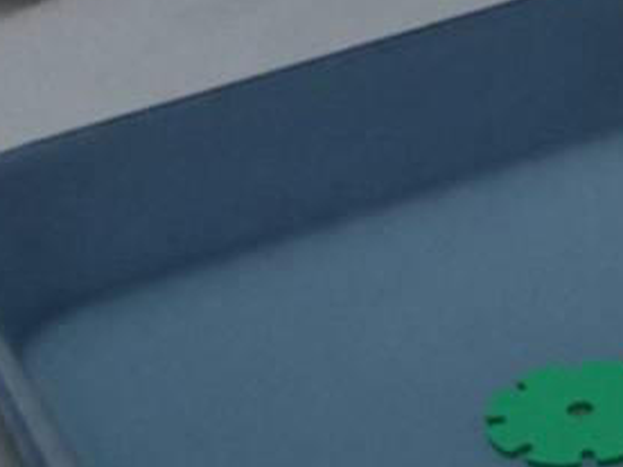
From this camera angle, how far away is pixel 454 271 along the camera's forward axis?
350 millimetres

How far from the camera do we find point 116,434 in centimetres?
31.6

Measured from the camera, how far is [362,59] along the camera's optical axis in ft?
1.240

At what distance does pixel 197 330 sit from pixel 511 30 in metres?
0.103

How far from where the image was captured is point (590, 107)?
0.396 metres

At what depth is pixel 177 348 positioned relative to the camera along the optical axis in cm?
34.2

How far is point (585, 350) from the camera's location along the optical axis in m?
0.311

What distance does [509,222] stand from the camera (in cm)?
36.7

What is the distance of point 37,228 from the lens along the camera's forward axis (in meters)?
0.360

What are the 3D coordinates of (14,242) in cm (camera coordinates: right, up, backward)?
(-6.1, -0.2, -35.7)

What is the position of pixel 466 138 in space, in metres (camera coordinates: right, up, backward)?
(0.035, 0.022, -0.387)

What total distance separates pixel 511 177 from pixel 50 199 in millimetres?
104

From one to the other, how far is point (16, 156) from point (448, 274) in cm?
9.2

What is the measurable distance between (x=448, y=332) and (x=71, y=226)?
0.087 meters

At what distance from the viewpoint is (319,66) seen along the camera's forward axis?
1.231 feet

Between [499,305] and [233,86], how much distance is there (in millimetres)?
79

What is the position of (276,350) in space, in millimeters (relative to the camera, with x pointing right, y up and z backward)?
(-7, -23, -333)

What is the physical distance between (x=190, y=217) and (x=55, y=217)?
0.029m
